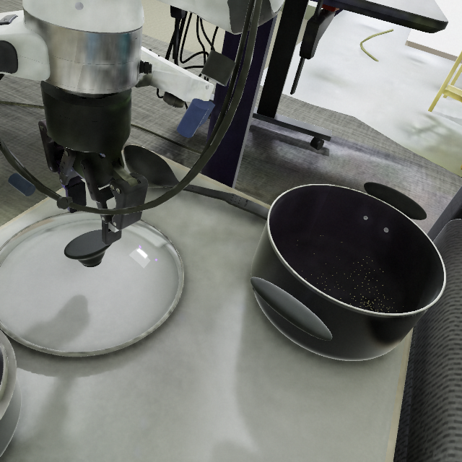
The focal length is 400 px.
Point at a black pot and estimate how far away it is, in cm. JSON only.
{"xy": [311, 271], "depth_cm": 58.7}
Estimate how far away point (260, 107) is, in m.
1.768
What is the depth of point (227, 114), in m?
0.263
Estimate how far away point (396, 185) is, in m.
1.721
